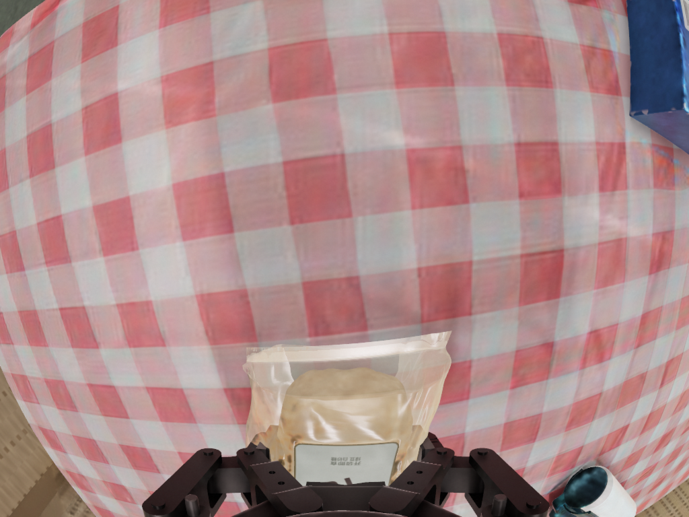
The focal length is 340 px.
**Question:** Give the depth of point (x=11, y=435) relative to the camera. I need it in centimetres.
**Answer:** Roughly 27.3 cm.

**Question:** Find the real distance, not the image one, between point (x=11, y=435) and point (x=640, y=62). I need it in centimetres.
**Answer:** I get 81.3 cm.

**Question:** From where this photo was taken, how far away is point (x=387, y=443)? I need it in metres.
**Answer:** 0.130 m from the camera.

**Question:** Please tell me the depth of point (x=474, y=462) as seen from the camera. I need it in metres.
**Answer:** Maybe 0.120 m.

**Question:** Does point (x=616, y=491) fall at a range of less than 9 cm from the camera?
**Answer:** No.

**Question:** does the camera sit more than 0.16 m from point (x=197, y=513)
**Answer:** No.

